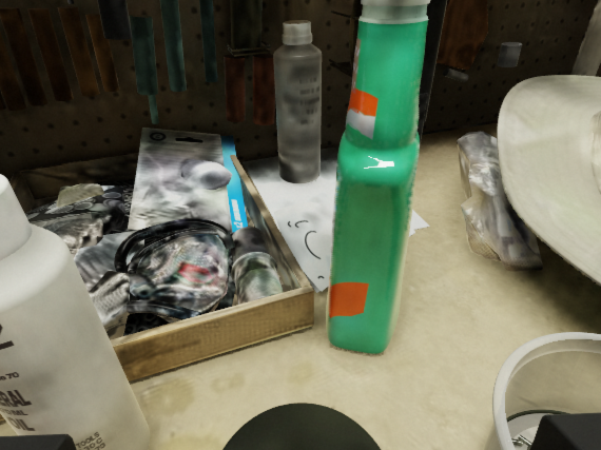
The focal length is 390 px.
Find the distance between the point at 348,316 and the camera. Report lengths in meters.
0.26 m
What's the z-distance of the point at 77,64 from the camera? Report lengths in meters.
0.39 m
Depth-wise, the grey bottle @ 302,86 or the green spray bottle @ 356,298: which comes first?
the green spray bottle
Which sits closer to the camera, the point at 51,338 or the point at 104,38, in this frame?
the point at 51,338
